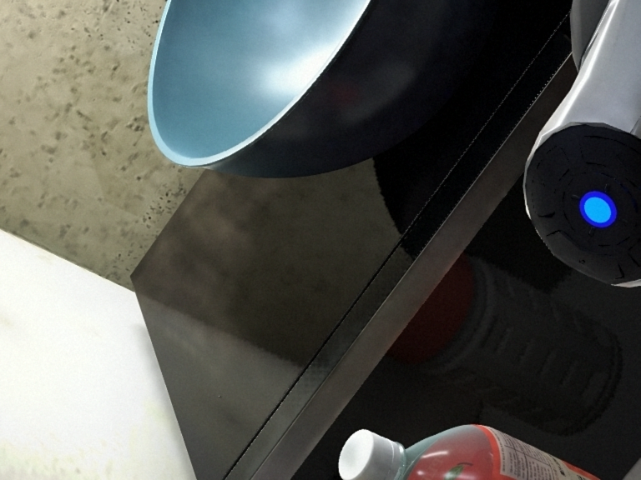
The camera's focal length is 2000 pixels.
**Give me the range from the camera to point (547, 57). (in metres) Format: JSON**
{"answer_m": 1.18}

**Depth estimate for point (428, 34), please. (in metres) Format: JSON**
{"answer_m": 1.15}

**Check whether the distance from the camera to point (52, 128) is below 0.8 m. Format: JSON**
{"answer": false}

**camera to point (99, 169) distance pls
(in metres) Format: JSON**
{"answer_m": 1.56}

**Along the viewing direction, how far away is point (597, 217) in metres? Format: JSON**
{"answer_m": 0.78}

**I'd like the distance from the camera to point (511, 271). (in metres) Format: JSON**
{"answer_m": 1.22}

